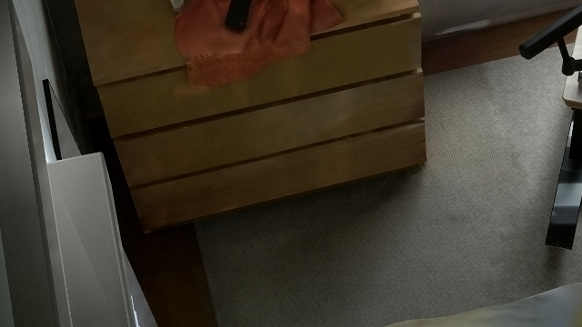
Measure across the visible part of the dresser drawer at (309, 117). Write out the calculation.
Actual size ≈ 80.4 cm
Opposite edges: (120, 163), (423, 91)
Size in pixels = √((423 - 120)² + (163 - 91)²) = 311 px
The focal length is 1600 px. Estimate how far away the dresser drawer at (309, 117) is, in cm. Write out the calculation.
Depth = focal length · actual size / size in pixels = 1600 · 80.4 / 311 = 413.6 cm
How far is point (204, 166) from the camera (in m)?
4.169
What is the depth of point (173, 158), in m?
4.105
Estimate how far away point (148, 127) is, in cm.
399.6
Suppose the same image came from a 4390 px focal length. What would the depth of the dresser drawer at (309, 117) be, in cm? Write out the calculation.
Depth = focal length · actual size / size in pixels = 4390 · 80.4 / 311 = 1134.9 cm
